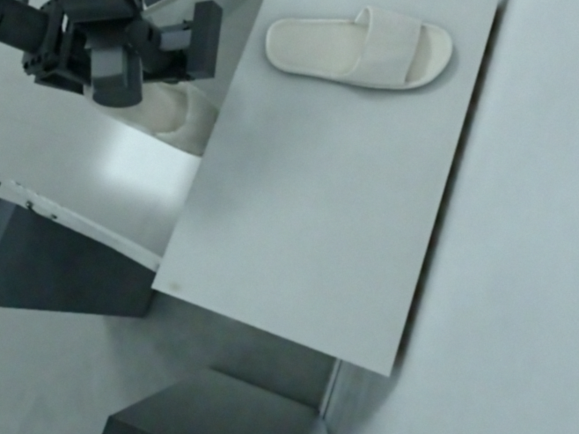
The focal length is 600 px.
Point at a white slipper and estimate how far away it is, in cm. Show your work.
Position in the image: (414, 62)
Endpoints: (269, 27), (447, 62)
Apparent span = √((447 − 269)² + (62 − 27)²) = 181 px
True span ≈ 24.9 cm
Distance from the camera = focal length × true span ÷ apparent span = 600 × 24.9 ÷ 181 = 82.5 cm
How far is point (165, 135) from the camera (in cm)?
84.9
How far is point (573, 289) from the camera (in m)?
0.348
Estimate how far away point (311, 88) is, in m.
0.835
